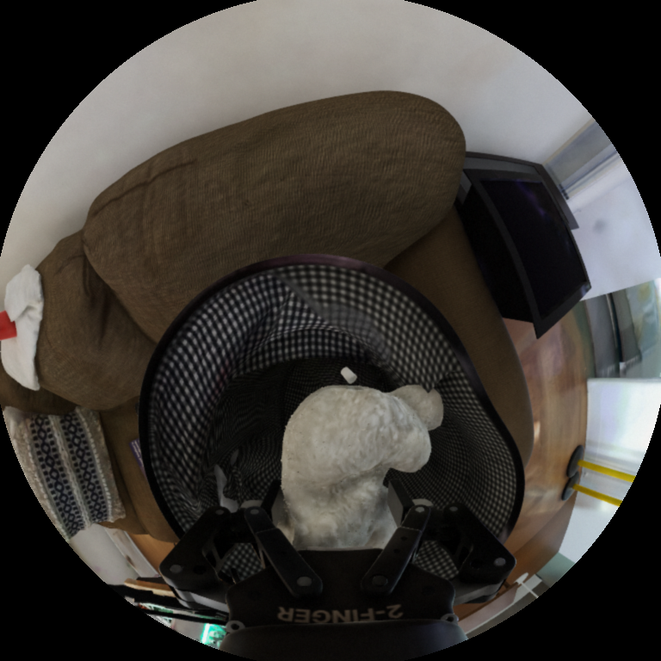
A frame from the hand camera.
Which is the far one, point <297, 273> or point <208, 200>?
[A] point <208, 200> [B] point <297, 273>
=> A
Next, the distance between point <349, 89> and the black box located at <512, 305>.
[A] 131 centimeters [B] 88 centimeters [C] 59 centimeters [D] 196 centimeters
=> C
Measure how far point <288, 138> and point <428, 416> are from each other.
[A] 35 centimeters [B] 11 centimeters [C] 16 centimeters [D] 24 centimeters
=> A
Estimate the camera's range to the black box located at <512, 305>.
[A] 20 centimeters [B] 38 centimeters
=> B
